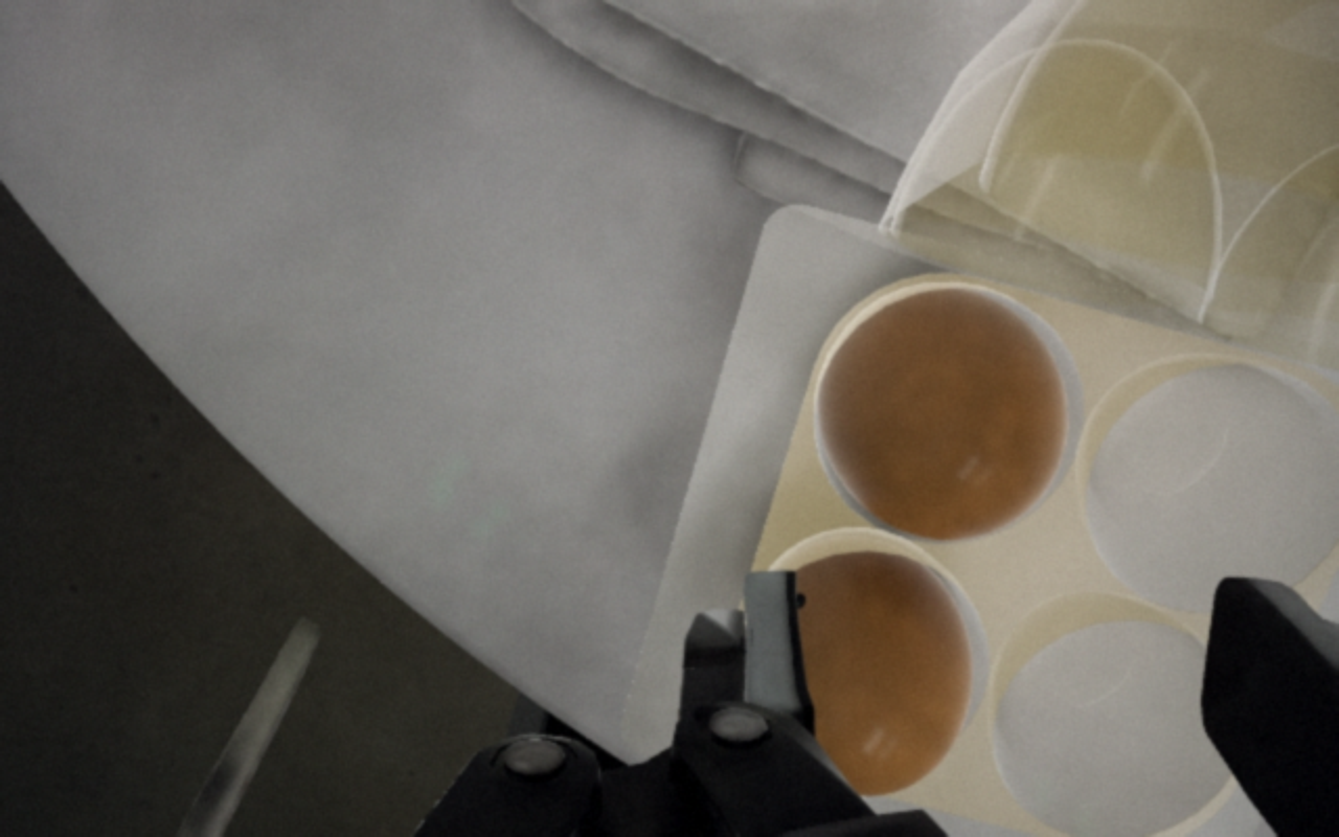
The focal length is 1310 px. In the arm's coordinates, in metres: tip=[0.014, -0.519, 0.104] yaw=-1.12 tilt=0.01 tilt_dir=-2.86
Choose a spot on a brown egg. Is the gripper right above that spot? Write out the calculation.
Brown egg: pixel (942, 436)
Going straight down, the gripper lands at: (942, 519)
Offset right in the picture ≈ -0.001 m
Offset up in the picture ≈ 0.014 m
Picture right, in the arm's axes = (cos(yaw), sin(yaw)) = (cos(-1.12), sin(-1.12)) = (0.436, -0.900)
Picture up, in the arm's axes = (-sin(yaw), cos(yaw)) = (0.900, 0.436)
Move = offset right · picture right + offset up · picture up = -0.001 · (0.436, -0.900) + 0.014 · (0.900, 0.436) = (0.012, 0.007) m
Goal = tip + move = (0.014, -0.519) + (0.012, 0.007) = (0.026, -0.512) m
Distance to move = √(0.012² + 0.007²) = 0.014 m
Lined up (within 0.02 m)? 0.014 < 0.02, so yes
